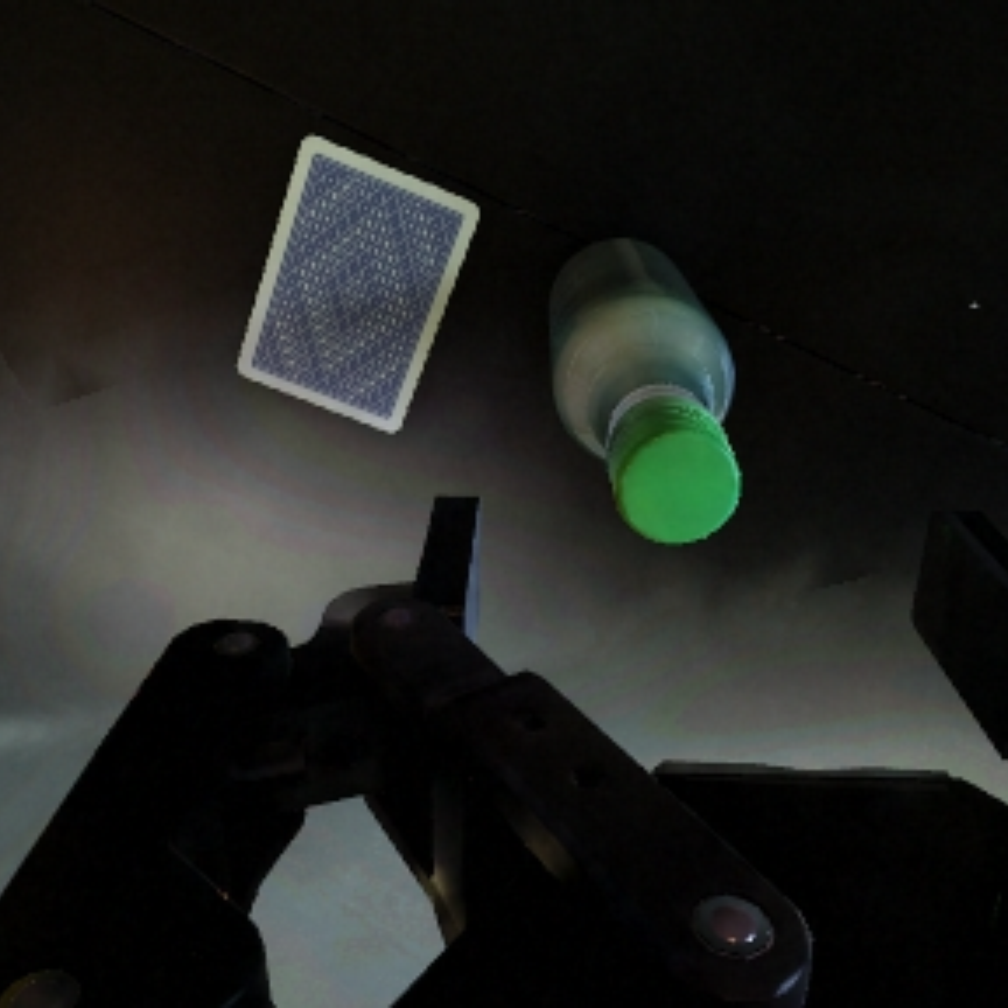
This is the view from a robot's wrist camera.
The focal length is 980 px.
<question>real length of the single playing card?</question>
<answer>Roughly 89mm</answer>
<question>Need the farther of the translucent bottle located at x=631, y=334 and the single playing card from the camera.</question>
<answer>The single playing card</answer>
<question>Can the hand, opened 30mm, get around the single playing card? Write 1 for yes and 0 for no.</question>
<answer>0</answer>
